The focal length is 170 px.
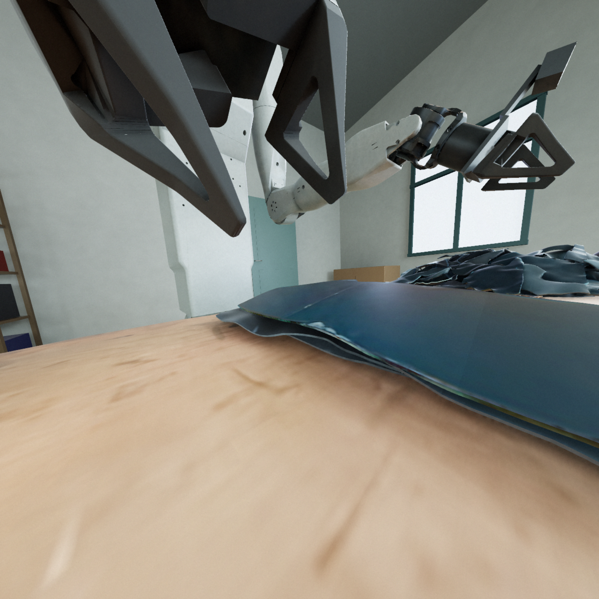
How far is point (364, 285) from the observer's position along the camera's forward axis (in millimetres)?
107

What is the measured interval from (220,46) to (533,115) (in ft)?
1.167

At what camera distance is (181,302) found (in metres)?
0.467

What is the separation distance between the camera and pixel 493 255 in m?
0.279

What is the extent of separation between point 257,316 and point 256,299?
0.131 feet

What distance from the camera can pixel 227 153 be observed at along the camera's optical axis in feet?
1.402

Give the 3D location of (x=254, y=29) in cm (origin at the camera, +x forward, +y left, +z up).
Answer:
(7.7, 2.0, 12.0)

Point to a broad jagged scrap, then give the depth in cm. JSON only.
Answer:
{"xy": [486, 281], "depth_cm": 24.2}

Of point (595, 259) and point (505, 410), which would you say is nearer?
point (505, 410)

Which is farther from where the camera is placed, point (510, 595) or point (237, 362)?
point (237, 362)

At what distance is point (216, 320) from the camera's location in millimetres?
169

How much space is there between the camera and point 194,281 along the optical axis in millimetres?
401

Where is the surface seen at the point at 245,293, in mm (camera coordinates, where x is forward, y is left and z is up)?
(488, 152, 18)

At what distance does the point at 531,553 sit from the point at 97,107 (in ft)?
0.524

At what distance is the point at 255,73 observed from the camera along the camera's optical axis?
0.114 m

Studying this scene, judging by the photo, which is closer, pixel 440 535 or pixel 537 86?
pixel 440 535

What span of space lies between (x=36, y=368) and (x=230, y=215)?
12.9cm

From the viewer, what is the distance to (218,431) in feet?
0.152
